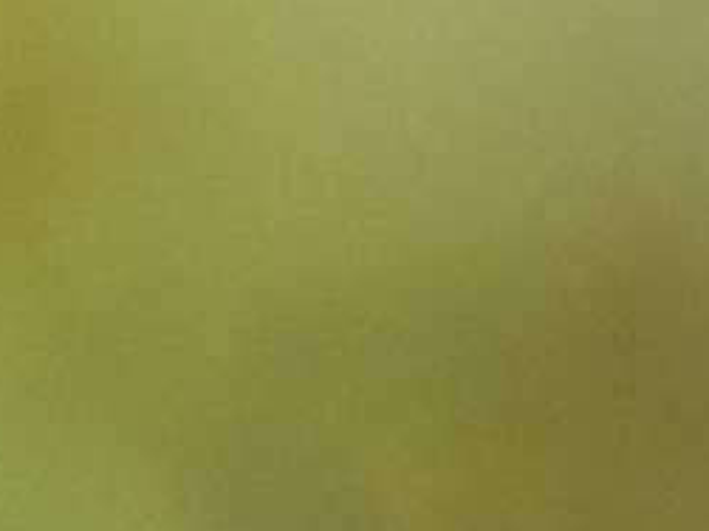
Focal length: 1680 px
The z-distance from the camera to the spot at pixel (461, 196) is 23 cm.
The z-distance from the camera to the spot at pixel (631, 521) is 24 cm.
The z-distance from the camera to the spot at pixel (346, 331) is 23 cm.
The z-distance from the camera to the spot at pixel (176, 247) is 23 cm.
